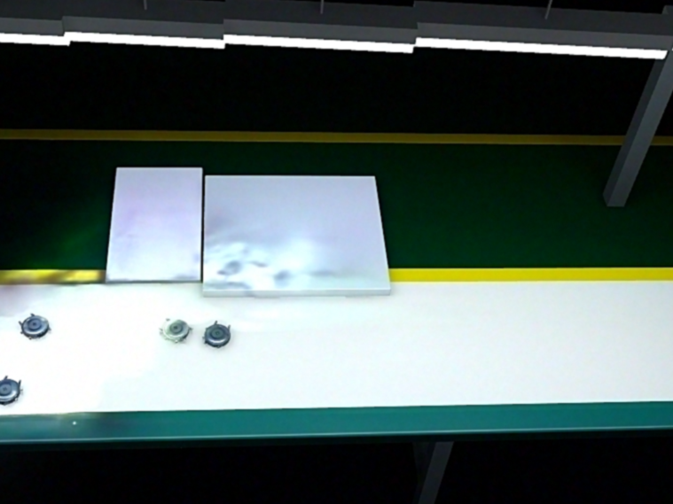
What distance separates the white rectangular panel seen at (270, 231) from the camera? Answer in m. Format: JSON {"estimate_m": 2.07}
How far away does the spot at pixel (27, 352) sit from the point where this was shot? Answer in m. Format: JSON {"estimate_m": 1.85}
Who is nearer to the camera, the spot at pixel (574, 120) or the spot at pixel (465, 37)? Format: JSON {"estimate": "spot at pixel (465, 37)"}
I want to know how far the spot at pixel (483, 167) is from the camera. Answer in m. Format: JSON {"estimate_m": 2.30}
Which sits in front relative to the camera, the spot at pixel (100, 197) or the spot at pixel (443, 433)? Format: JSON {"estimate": "spot at pixel (443, 433)"}
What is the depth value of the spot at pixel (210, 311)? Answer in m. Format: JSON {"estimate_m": 1.95}
